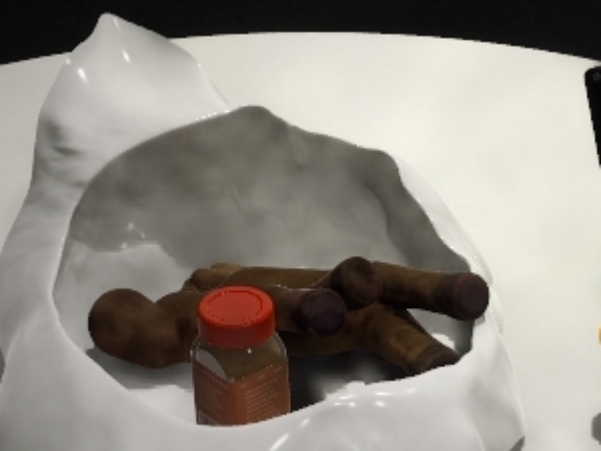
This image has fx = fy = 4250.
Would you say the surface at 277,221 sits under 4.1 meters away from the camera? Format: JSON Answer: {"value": true}
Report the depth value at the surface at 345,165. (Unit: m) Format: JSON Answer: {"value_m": 2.60}
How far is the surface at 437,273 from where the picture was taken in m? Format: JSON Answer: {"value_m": 2.49}
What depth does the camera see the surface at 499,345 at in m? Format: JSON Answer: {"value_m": 2.48}
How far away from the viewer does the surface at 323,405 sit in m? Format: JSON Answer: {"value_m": 2.39}
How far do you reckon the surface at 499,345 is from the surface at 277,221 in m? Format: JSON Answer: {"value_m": 0.21}
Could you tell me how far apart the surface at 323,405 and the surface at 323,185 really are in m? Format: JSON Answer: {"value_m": 0.26}
